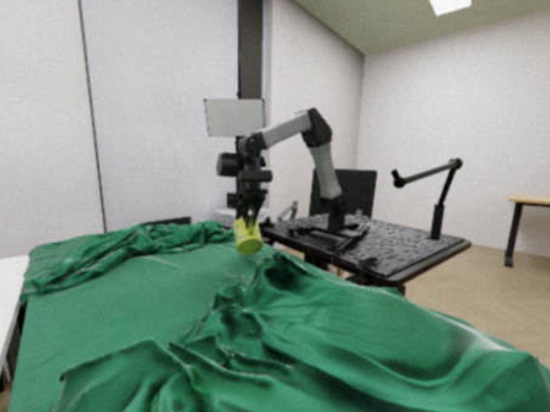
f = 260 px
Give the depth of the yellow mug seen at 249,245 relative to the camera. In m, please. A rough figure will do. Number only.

0.8

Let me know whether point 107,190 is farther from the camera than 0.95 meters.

Yes

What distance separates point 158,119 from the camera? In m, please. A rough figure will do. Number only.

2.0

